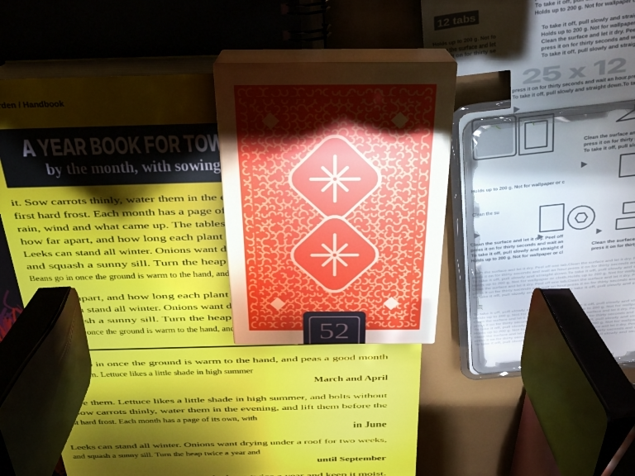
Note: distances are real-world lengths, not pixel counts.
Query: Measure the straight-line distance from the spot at (330, 51) to the spot at (208, 451).
Result: About 16.3 centimeters.
Query: Tell me the distance from the camera to the spot at (455, 287).
Result: About 28.8 centimeters.
Query: What distance is the spot at (417, 278) from the camera at?
Result: About 21.3 centimeters.
Query: Please tell me the depth of the spot at (330, 51) as seen from the camera.
Result: About 19.7 centimeters.
Query: Based on this photo, what's the distance between the spot at (567, 121) and the spot at (417, 278)?
Result: About 7.9 centimeters.
Query: How much distance separates the camera from the spot at (567, 121)?
Result: About 23.5 centimeters.
Query: From the camera, how far is the spot at (592, 201)?
Result: About 24.8 centimeters.
